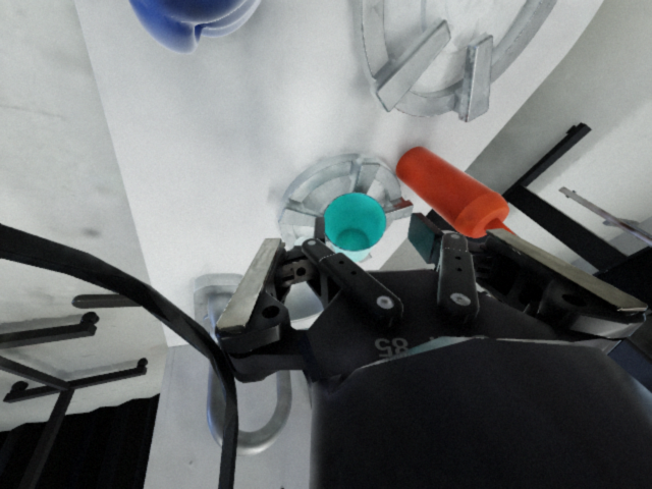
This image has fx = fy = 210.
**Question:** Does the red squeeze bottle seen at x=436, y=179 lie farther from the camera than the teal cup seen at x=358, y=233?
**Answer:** no

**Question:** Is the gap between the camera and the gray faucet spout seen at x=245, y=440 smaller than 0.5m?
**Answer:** yes

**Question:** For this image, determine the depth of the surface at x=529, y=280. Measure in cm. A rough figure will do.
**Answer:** 9

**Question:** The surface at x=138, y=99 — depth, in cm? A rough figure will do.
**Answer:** 12

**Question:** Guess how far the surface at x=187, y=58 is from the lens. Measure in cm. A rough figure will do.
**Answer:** 11

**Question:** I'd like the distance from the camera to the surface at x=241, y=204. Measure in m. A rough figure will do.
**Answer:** 0.19

